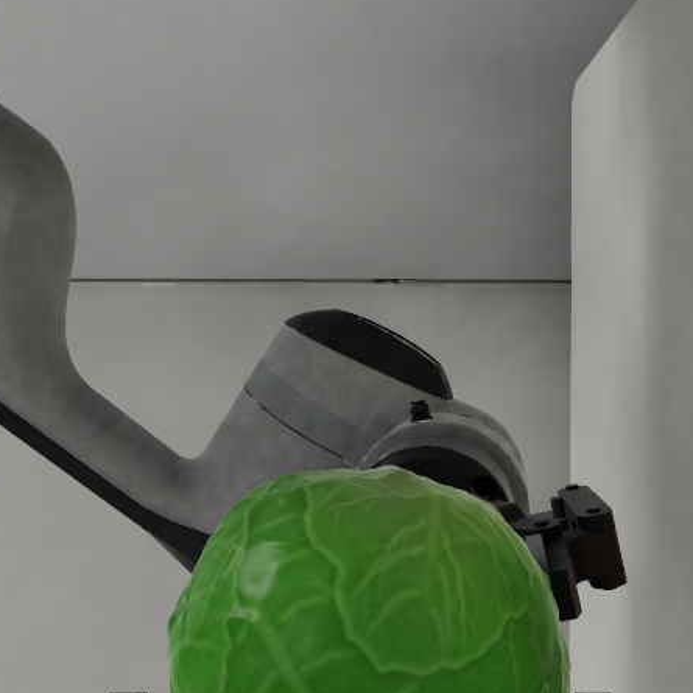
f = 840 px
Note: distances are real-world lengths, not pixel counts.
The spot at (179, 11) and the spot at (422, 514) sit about 76.2 cm from each other.
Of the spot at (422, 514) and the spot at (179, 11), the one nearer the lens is the spot at (422, 514).
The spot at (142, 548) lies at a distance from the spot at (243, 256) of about 30.0 cm.
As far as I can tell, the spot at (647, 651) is 55.9 cm from the camera.
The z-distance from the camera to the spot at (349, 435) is 47.0 cm.
